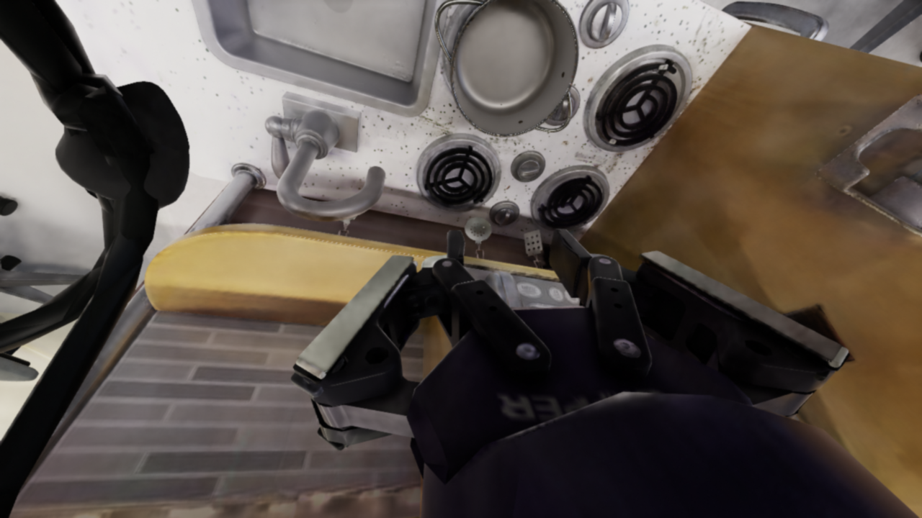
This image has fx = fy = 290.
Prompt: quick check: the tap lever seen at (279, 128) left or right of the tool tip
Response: The answer is left.

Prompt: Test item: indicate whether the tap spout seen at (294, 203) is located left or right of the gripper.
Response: I'm going with left.

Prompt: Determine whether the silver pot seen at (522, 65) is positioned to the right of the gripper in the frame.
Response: Yes

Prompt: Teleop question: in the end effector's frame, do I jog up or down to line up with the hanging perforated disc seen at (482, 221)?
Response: You'd move down.

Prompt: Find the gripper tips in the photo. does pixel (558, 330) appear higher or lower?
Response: Pixel (558, 330) is lower in the photo.

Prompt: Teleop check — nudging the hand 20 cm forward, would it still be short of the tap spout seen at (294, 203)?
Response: No

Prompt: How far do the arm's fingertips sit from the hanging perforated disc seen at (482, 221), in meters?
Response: Roughly 0.299 m.

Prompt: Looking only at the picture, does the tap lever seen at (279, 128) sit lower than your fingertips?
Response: No.

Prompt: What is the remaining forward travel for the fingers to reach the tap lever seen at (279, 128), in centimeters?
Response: I'd say 23.7 cm.

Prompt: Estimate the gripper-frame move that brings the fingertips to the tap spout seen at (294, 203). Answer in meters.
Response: Go 0.176 m to the left, 0.012 m down and 0.114 m forward.

